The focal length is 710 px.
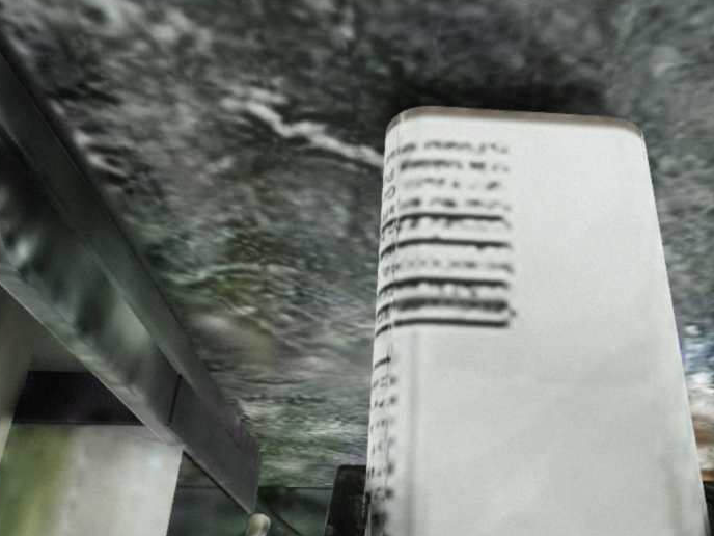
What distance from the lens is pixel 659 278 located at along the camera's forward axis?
0.158 m

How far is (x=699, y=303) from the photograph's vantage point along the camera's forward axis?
310mm

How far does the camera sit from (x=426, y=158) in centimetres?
17.2

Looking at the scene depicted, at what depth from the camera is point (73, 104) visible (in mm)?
219

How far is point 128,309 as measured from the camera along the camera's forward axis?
298 mm

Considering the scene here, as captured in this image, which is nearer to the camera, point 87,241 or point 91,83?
point 91,83

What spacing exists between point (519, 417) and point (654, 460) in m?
0.027

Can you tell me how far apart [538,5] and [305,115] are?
0.253ft

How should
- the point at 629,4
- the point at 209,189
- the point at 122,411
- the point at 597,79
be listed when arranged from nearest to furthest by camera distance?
the point at 629,4 < the point at 597,79 < the point at 209,189 < the point at 122,411

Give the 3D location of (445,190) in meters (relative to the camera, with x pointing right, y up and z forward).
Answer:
(0.021, 0.018, 0.167)

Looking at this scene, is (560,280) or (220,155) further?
(220,155)

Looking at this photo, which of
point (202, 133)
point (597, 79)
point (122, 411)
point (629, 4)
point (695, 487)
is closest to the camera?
point (695, 487)

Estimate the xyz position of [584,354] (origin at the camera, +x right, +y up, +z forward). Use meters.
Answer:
(0.048, -0.018, 0.148)

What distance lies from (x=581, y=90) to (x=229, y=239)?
148mm

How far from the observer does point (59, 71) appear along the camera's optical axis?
20.7cm

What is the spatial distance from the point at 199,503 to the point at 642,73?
1.119ft

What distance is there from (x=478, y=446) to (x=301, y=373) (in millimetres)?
277

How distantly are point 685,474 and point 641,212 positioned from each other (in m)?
0.061

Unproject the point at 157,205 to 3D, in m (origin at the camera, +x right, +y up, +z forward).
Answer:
(-0.072, 0.023, 0.265)

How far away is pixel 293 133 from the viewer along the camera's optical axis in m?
0.224

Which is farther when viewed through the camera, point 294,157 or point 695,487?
point 294,157

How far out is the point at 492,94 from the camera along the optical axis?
0.663 ft

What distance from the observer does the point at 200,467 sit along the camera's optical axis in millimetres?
421
